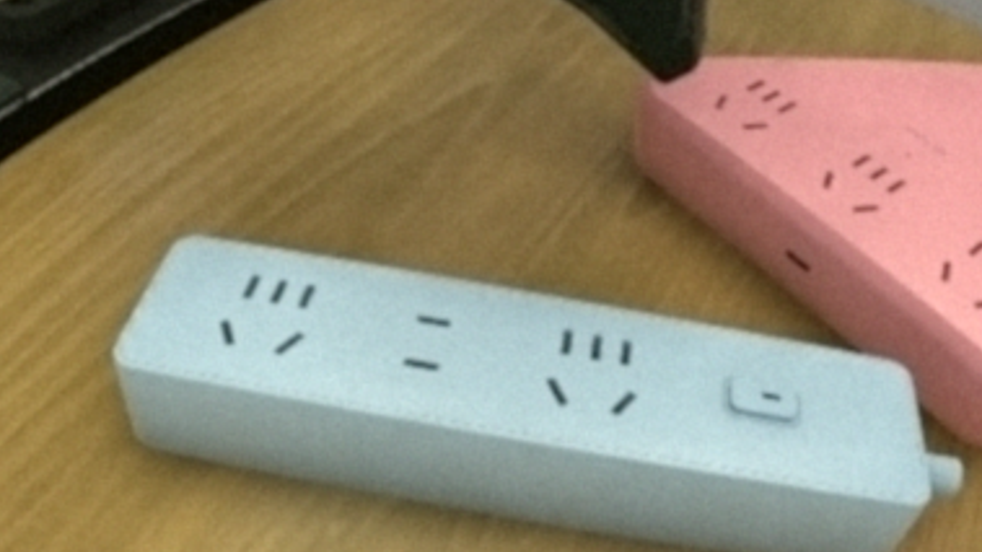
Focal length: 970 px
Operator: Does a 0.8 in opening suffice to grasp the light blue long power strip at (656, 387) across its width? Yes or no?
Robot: No
